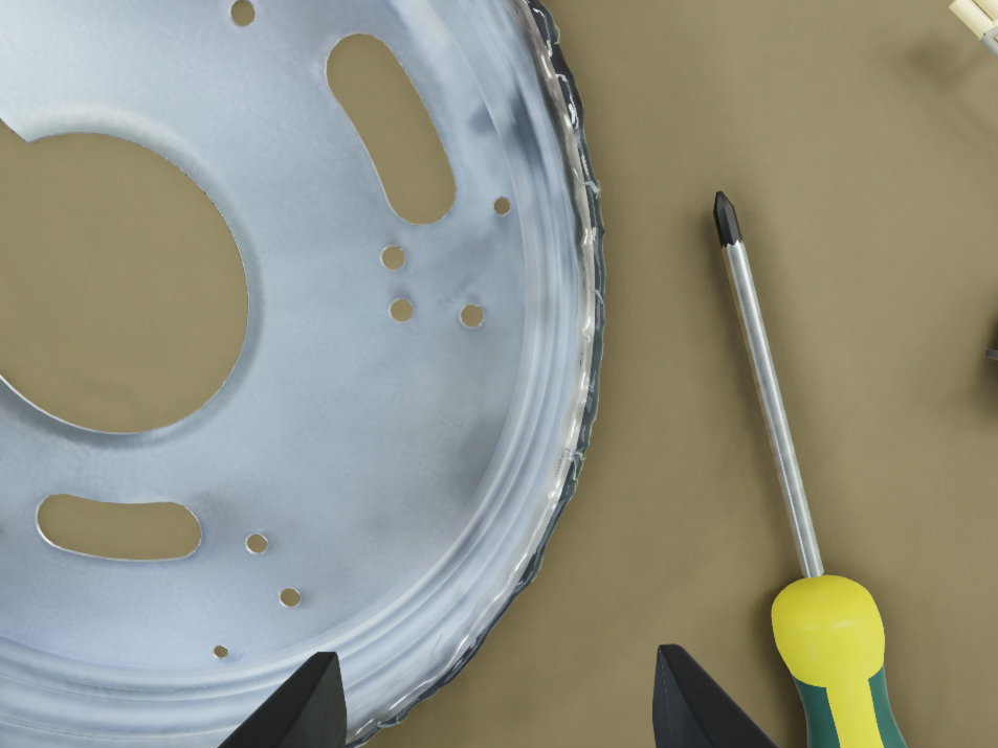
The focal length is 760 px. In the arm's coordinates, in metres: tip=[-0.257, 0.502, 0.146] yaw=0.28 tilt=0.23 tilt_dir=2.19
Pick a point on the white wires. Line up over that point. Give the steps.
White wires: at (992, 29)
Spot straight below the gripper: (528, 501)
Gap right in the picture ≈ 0.093 m
Gap up in the picture ≈ 0.098 m
Picture right, in the arm's axes = (cos(yaw), sin(yaw)) = (cos(0.28), sin(0.28)) = (0.961, 0.276)
Picture up, in the arm's axes = (-sin(yaw), cos(yaw)) = (-0.276, 0.961)
Move = gap right × picture right + gap up × picture up = 0.093 × (0.961, 0.276) + 0.098 × (-0.276, 0.961) = (0.062, 0.120) m
Goal = tip + move = (-0.257, 0.502) + (0.062, 0.120) = (-0.195, 0.622) m
Length of the move = √(0.062² + 0.120²) = 0.135 m
Lined up before moving (within 0.02 m)? 0.135 ≥ 0.02, so no
